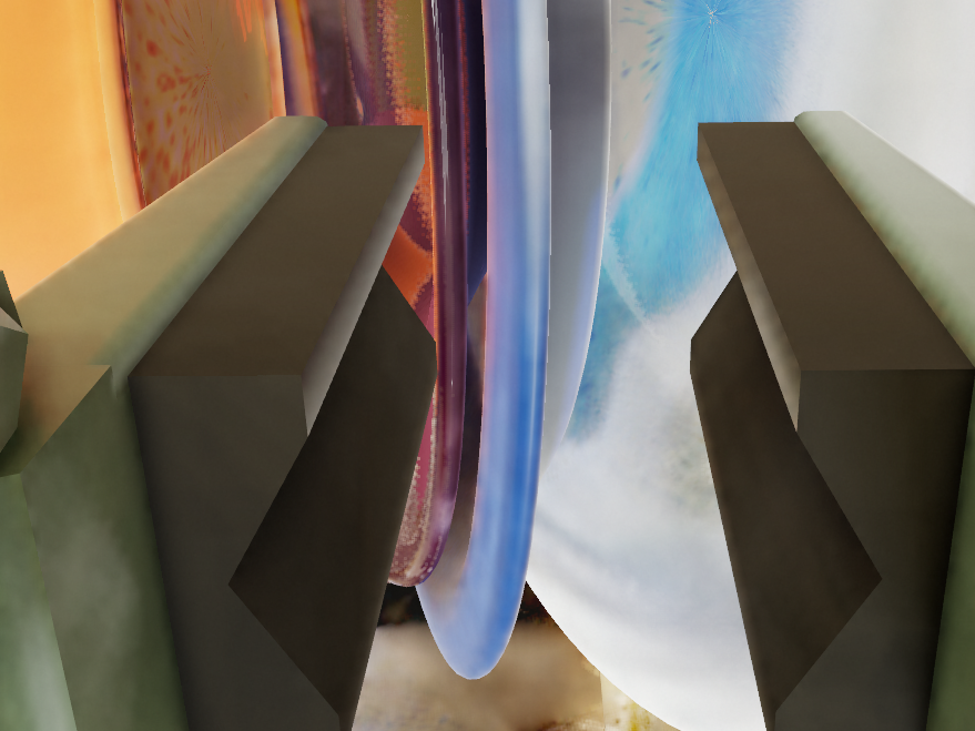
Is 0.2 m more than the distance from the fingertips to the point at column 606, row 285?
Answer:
Yes
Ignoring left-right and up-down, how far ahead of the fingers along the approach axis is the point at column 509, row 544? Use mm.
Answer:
Something like 31 mm.
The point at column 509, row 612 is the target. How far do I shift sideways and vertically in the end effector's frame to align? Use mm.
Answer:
Move 7 mm left and 59 mm down.
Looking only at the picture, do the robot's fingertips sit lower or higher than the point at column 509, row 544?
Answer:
In the picture, the robot's fingertips appear higher than the point at column 509, row 544.
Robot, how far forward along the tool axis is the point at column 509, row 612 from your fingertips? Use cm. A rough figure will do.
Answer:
Something like 4 cm.
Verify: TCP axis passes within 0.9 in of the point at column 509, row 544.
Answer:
No
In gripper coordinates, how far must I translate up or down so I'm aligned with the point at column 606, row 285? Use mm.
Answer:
Move 59 mm down.
